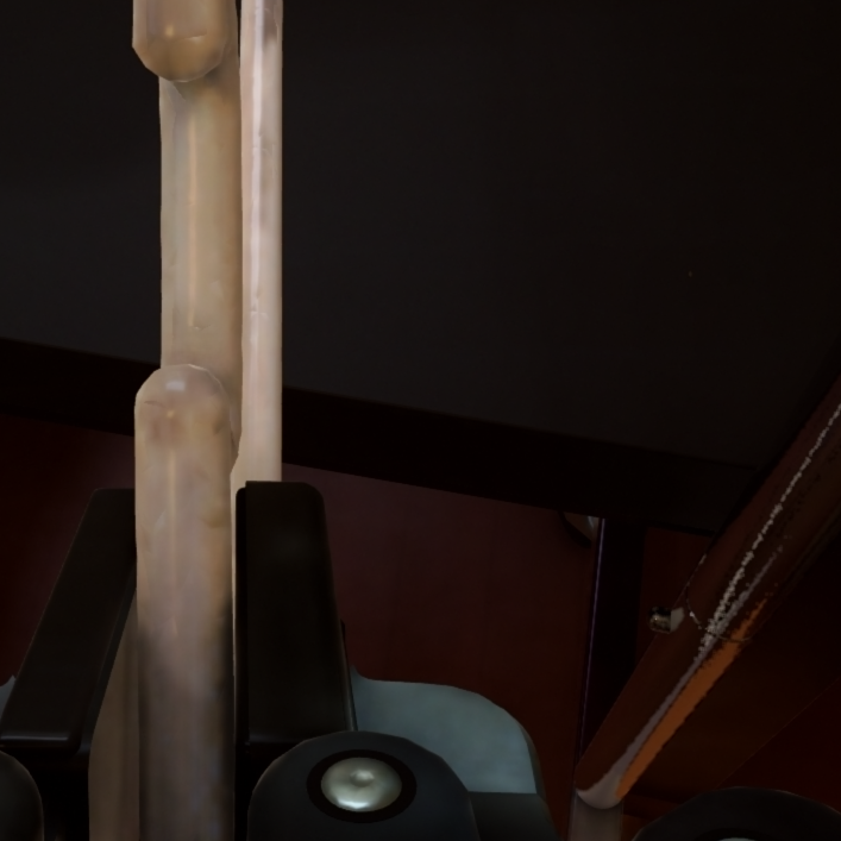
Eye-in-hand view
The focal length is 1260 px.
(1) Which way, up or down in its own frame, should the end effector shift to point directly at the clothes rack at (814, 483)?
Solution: down
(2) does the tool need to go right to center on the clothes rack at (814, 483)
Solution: Yes.
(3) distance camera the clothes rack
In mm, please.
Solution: 292
